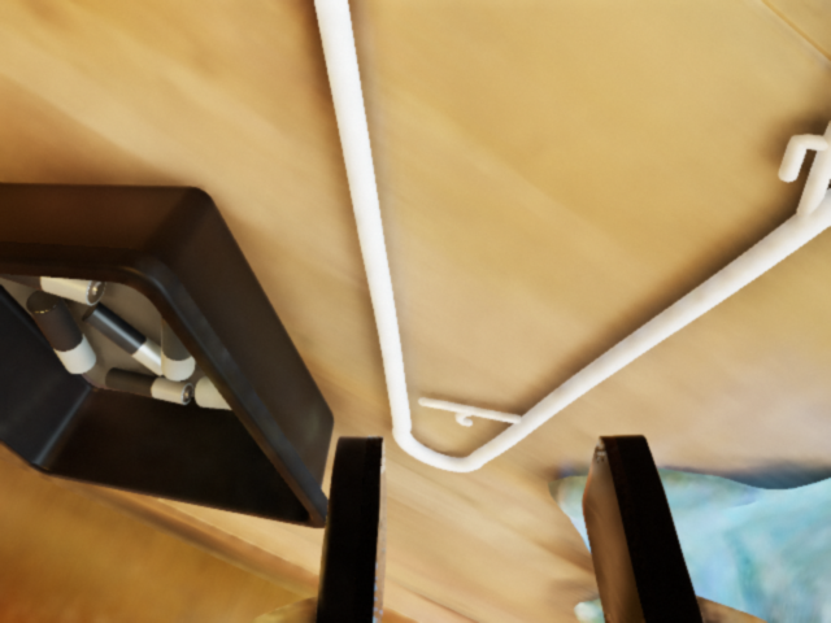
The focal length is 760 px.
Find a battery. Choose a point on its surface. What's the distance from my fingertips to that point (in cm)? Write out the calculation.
Where the fingertips would meet: pixel (487, 465), depth ≈ 12.0 cm
Battery: pixel (44, 316), depth ≈ 32.1 cm
Forward = object depth − fingertip depth = 32.1 − 12.0 = 20.1 cm
Right of the fingertips ≈ -16.9 cm
Down from the fingertips ≈ -2.3 cm
Straight-line distance = √(forward² + right² + down²) = √(20.1² + (-16.9)² + (-2.3)²) = 26.4 cm
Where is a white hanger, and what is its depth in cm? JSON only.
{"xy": [713, 292], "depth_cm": 21.0}
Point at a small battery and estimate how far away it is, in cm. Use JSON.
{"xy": [136, 345], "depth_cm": 33.1}
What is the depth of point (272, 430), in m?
0.273
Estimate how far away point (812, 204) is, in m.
0.179
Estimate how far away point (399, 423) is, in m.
0.326
